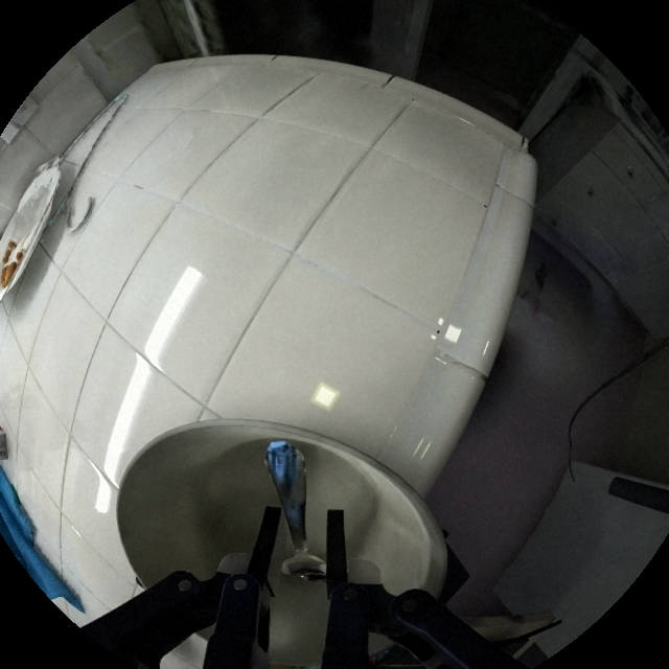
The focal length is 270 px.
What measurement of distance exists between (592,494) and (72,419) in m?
1.66

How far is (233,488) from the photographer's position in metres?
0.13

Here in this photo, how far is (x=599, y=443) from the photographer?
0.98m

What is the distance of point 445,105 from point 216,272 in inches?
10.81

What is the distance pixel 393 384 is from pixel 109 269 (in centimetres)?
23.3

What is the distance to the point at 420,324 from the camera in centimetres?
15.3

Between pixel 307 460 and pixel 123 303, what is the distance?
0.17m

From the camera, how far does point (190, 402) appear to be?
146mm

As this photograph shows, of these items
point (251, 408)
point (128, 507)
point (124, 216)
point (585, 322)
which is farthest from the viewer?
point (585, 322)

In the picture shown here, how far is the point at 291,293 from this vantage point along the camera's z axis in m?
0.16

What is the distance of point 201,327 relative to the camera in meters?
0.15

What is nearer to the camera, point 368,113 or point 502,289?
point 502,289

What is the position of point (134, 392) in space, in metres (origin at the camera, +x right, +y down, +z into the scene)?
(-0.138, 0.040, 0.146)

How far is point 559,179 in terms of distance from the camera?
0.82 metres

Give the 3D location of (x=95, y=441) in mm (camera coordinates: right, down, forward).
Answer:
(-188, 84, 139)

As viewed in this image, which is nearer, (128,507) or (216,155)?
(128,507)

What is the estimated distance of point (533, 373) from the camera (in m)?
1.06

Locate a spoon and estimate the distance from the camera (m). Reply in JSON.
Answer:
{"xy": [282, 465], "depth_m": 0.083}
